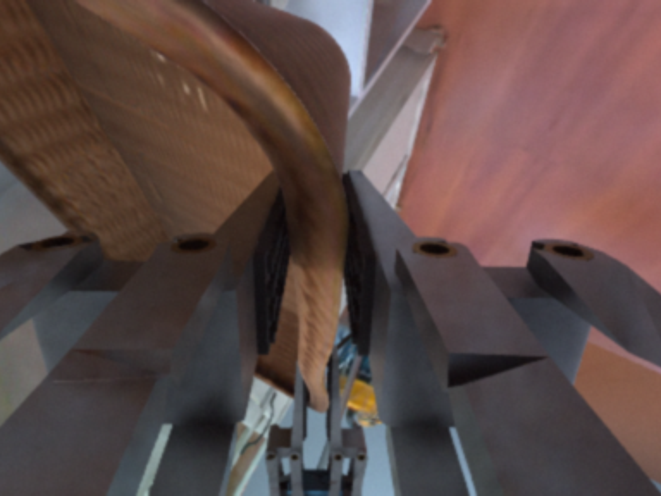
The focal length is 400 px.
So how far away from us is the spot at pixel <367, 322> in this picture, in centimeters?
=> about 7 centimeters
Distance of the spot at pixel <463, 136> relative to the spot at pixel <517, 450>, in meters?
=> about 1.40 meters
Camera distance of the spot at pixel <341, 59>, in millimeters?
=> about 119 millimeters
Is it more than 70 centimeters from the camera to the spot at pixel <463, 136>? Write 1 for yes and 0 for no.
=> 1
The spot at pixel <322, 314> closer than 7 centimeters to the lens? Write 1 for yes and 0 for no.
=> 0
